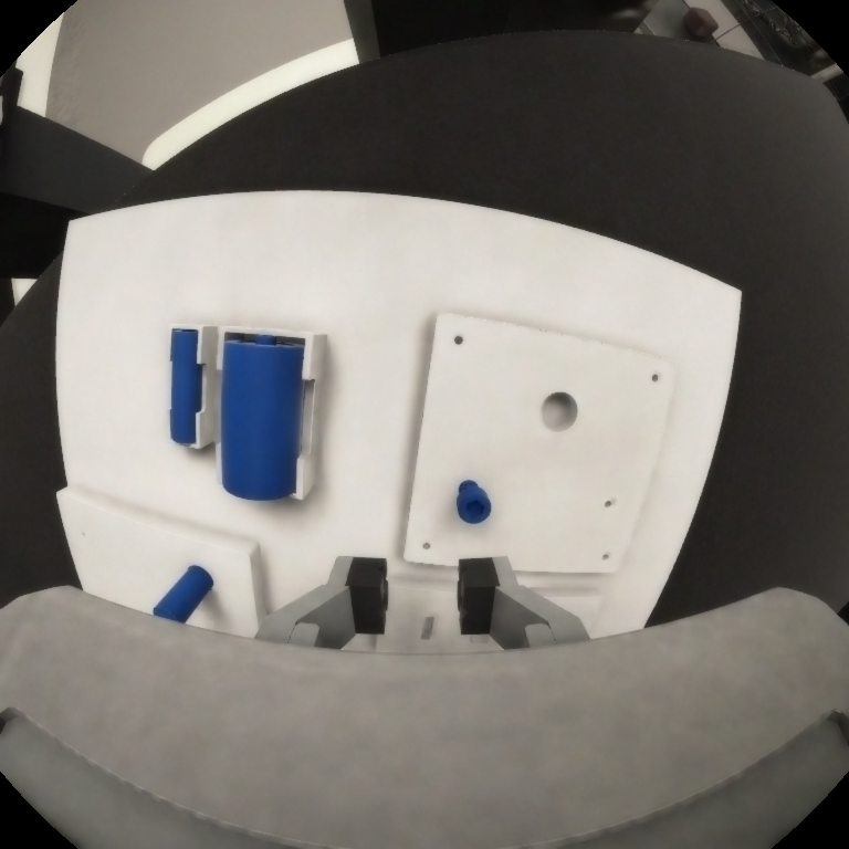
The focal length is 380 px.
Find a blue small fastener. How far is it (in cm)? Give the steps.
Position in the image: (470, 495)
Edge pixels: (456, 501), (490, 501)
Apparent span = 490 − 456 = 34 px
Actual span ≈ 1.2 cm
Distance = focal length × actual span / apparent span = 380 × 1.2 / 34 = 13.4 cm
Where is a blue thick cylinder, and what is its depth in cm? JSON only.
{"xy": [262, 462], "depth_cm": 12.9}
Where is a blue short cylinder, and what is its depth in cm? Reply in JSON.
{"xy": [188, 601], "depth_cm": 14.0}
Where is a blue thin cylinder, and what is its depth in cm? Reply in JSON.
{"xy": [186, 377], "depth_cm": 13.8}
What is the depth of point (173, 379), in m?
0.138
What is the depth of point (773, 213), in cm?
13.5
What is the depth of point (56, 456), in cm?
17.0
